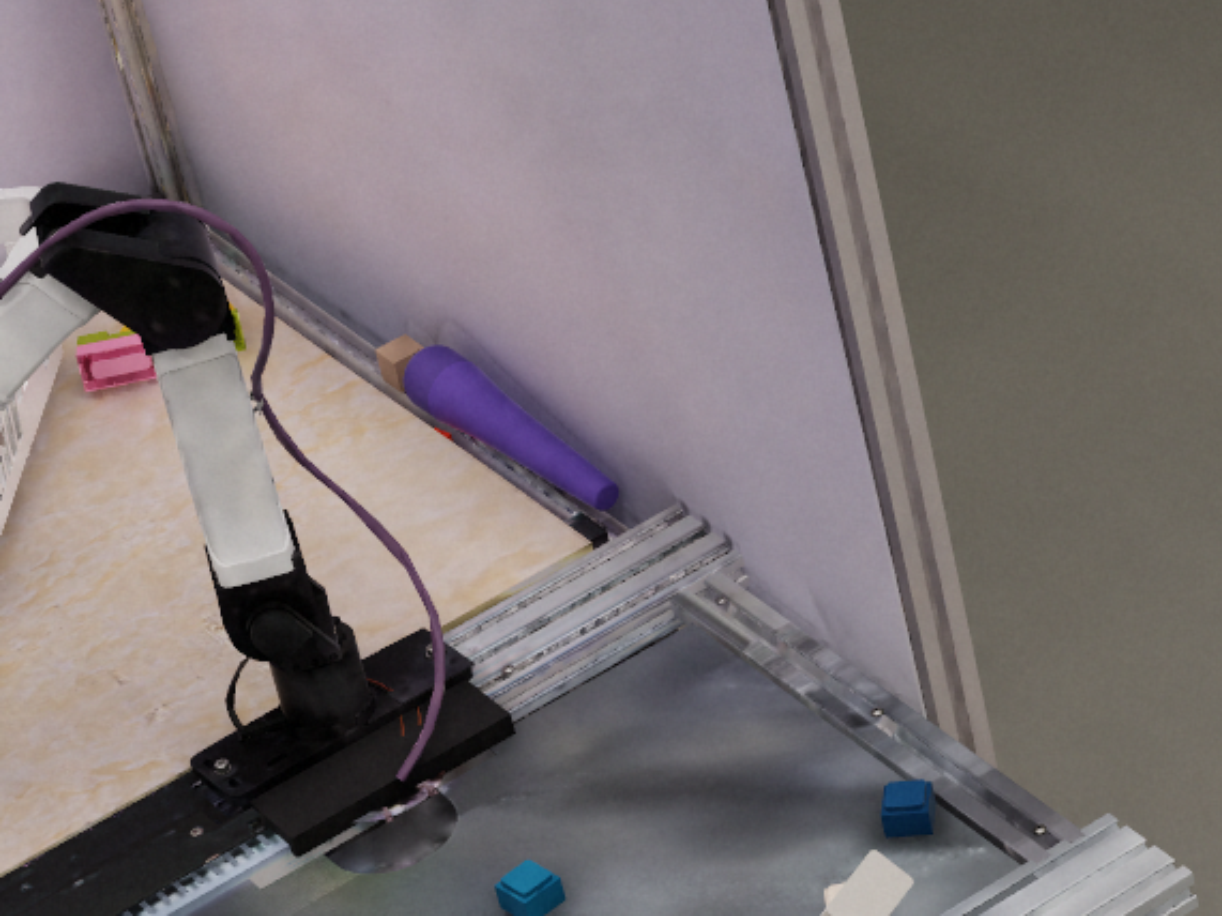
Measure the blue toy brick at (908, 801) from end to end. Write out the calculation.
Physical size: about 3.7 cm
Opposite edges: (907, 781), (911, 836)
Size in the image = sqrt((911 - 907)^2 + (836 - 781)^2) = 55 px
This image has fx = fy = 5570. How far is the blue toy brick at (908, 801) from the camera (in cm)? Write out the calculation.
Depth = focal length * physical size / size in the image = 5570 * 3.7 / 55 = 374.7 cm
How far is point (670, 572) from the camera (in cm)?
397.9
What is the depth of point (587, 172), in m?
3.889
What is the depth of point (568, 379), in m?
4.129
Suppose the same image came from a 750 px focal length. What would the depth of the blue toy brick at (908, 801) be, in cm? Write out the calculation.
Depth = focal length * physical size / size in the image = 750 * 3.7 / 55 = 50.5 cm
